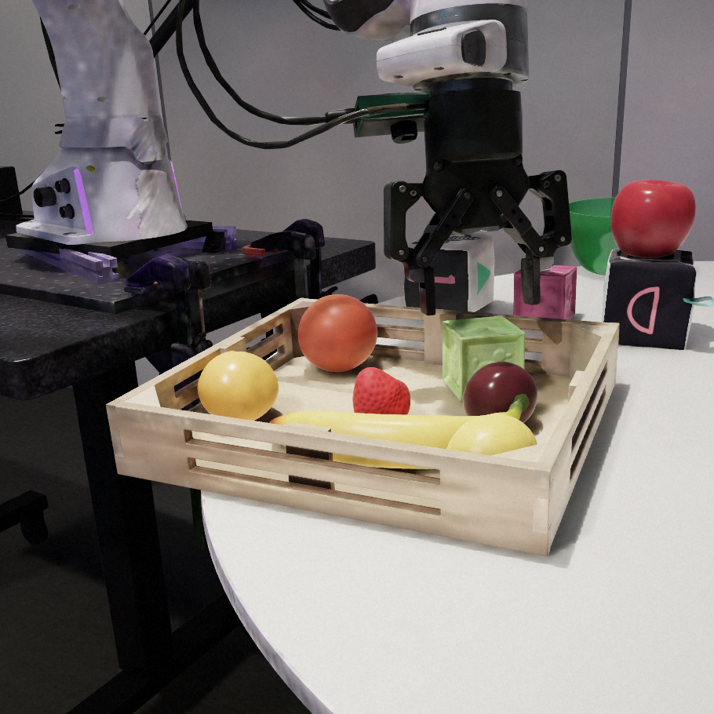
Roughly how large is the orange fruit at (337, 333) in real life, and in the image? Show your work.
Actual span ≈ 6.9 cm
Opposite edges: (298, 333), (377, 333)
Apparent span = 377 - 298 = 79 px
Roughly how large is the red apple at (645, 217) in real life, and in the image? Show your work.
Actual span ≈ 7.3 cm
Opposite edges: (611, 214), (692, 223)
Apparent span = √((692 - 611)² + (223 - 214)²) = 81 px
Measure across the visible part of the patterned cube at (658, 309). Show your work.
Actual span ≈ 8.4 cm
Opposite edges: (656, 347), (662, 257)
Apparent span = √((662 - 656)² + (347 - 257)²) = 90 px
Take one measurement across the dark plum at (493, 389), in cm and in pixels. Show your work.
Actual span ≈ 5.2 cm
Opposite edges: (466, 386), (537, 395)
Apparent span = √((537 - 466)² + (395 - 386)²) = 72 px
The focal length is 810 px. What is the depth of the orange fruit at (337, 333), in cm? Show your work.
Depth = focal length × actual span / apparent span = 810 × 6.9 / 79 = 70.7 cm
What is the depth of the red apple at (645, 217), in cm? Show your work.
Depth = focal length × actual span / apparent span = 810 × 7.3 / 81 = 73.0 cm
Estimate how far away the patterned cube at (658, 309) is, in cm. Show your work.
Depth = focal length × actual span / apparent span = 810 × 8.4 / 90 = 75.6 cm
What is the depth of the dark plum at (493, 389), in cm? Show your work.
Depth = focal length × actual span / apparent span = 810 × 5.2 / 72 = 58.5 cm
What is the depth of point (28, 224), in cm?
104.1
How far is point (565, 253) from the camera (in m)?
1.715
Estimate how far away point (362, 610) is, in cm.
41.1
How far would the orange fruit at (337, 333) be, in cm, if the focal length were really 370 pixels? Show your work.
Depth = focal length × actual span / apparent span = 370 × 6.9 / 79 = 32.3 cm
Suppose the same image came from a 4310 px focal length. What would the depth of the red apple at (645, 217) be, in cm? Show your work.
Depth = focal length × actual span / apparent span = 4310 × 7.3 / 81 = 388.4 cm
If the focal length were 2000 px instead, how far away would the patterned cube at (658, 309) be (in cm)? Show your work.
Depth = focal length × actual span / apparent span = 2000 × 8.4 / 90 = 186.7 cm
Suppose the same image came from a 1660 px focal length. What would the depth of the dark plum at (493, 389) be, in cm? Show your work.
Depth = focal length × actual span / apparent span = 1660 × 5.2 / 72 = 119.9 cm
